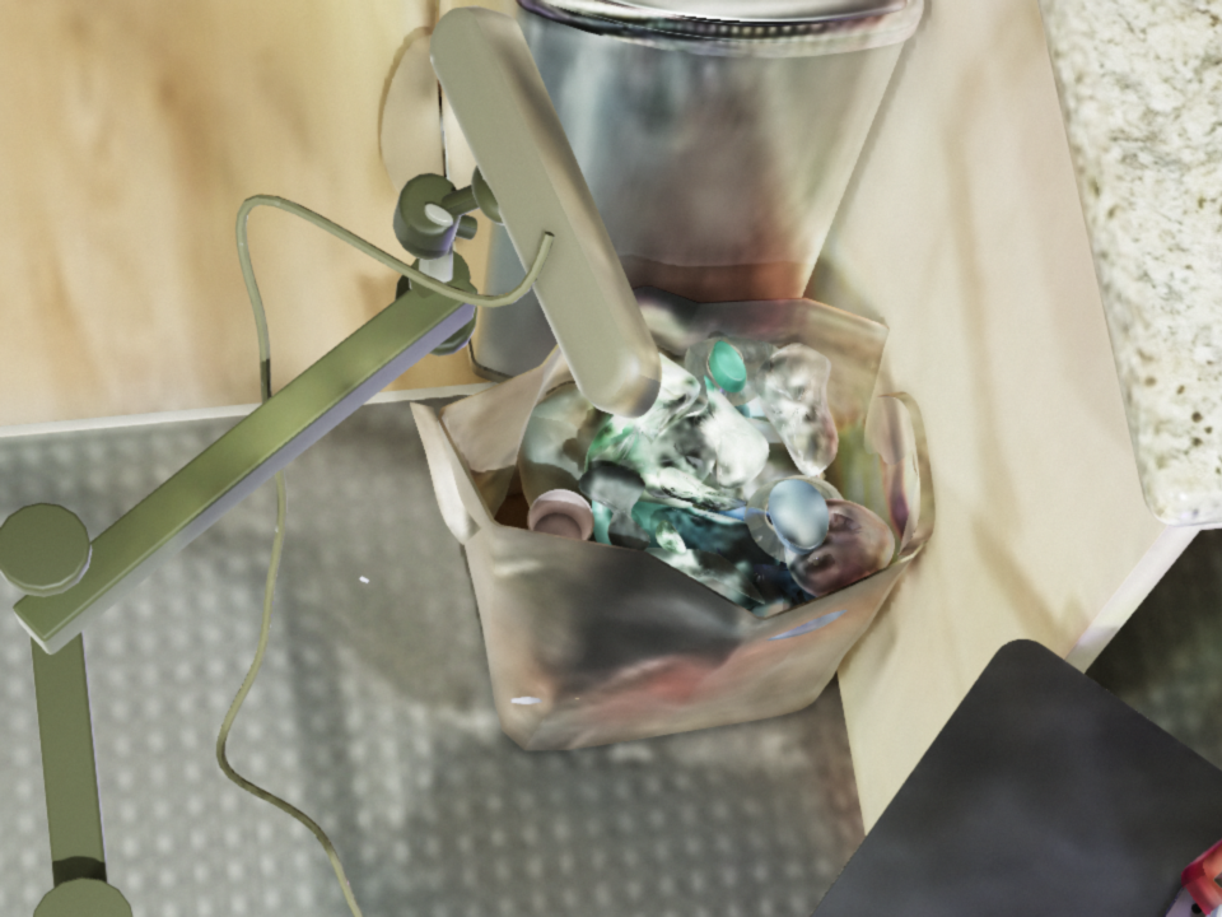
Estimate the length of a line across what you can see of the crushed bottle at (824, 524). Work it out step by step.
True span ≈ 6.5 cm
Edges: (786, 564), (848, 500)
Apparent span = √((848 − 786)² + (564 − 500)²) = 89 px
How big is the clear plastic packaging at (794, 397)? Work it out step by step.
True span ≈ 9.8 cm
Edges: (790, 345), (802, 473)
Apparent span = √((802 − 790)² + (473 − 345)²) = 129 px
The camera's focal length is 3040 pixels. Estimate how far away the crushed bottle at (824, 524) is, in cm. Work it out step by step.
Distance = focal length × true span ÷ apparent span = 3040 × 6.5 ÷ 89 = 222.0 cm
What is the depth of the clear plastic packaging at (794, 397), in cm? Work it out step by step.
Distance = focal length × true span ÷ apparent span = 3040 × 9.8 ÷ 129 = 230.9 cm
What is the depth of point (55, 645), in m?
1.172
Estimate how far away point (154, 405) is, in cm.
247.1
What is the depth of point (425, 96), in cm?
256.7
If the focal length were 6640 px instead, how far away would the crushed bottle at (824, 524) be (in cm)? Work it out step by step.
Distance = focal length × true span ÷ apparent span = 6640 × 6.5 ÷ 89 = 484.9 cm
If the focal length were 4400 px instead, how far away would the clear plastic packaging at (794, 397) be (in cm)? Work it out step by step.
Distance = focal length × true span ÷ apparent span = 4400 × 9.8 ÷ 129 = 334.3 cm
